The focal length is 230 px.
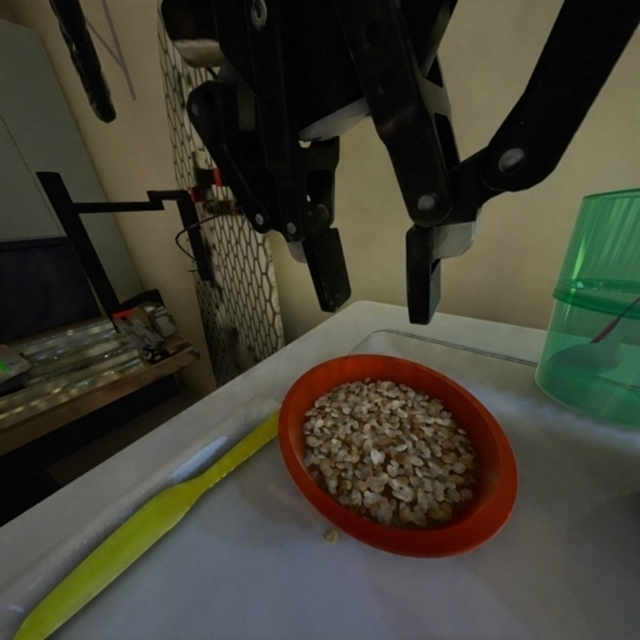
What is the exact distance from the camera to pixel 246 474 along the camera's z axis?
0.145 metres

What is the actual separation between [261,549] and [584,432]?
0.204 metres

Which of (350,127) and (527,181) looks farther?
(350,127)

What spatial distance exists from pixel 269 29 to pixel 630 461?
25.3 cm

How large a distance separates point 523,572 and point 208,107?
0.736ft

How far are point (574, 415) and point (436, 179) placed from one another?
0.204 m

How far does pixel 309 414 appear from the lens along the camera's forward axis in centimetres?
14.7

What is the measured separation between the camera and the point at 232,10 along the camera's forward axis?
0.071 meters

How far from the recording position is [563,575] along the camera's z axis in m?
0.091

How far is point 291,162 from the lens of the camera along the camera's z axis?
0.262 feet

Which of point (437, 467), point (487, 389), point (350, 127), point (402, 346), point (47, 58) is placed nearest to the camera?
point (350, 127)

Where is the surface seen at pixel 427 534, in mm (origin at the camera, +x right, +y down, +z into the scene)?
(35, 71, 76)

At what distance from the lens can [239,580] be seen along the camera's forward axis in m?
0.100

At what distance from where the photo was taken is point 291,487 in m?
0.133

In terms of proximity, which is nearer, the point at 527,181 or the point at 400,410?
the point at 527,181

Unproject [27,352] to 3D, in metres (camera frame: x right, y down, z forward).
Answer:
(-0.550, 0.060, 0.437)

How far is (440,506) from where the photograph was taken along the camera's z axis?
0.311 feet
